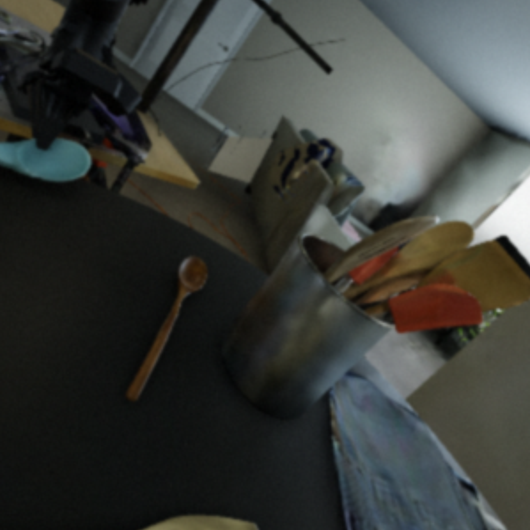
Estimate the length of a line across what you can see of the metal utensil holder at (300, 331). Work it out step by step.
Real size ≈ 12.2 cm
Opposite edges: (260, 288), (342, 375)
Apparent size = √((342 − 260)² + (375 − 288)²) = 120 px
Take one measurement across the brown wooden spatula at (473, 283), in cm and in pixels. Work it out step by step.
Real size ≈ 7.3 cm
Opposite edges: (450, 257), (495, 309)
Apparent size = √((495 − 450)² + (309 − 257)²) = 69 px
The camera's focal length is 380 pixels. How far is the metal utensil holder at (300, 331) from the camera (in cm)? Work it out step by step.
Depth = focal length × real size ÷ apparent size = 380 × 12.2 ÷ 120 = 38.6 cm
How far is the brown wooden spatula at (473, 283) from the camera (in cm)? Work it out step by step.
Depth = focal length × real size ÷ apparent size = 380 × 7.3 ÷ 69 = 40.2 cm
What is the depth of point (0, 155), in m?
0.403
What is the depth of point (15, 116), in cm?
57.8
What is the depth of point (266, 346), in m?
0.383
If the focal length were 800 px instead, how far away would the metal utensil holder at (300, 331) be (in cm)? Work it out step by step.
Depth = focal length × real size ÷ apparent size = 800 × 12.2 ÷ 120 = 81.3 cm
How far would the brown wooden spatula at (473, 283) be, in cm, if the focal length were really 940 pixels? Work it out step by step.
Depth = focal length × real size ÷ apparent size = 940 × 7.3 ÷ 69 = 99.4 cm
